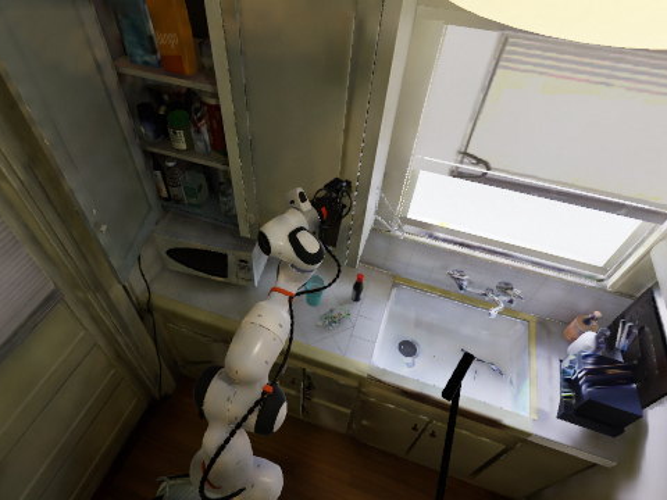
Between the spot at (84, 481) and the orange food package located at (167, 21), the more distant from the lens is the spot at (84, 481).
Between the dark container located at (153, 129) and the cabinet door located at (82, 82), the more distant from the lens is the dark container.
Between the blue bag located at (138, 35) and the spot at (82, 234), the more distant from the lens is the spot at (82, 234).
Between the spot at (232, 78) and the spot at (664, 314), the more distant from the lens is the spot at (664, 314).
Between the spot at (225, 384) and the spot at (596, 264), the more distant from the lens is the spot at (596, 264).
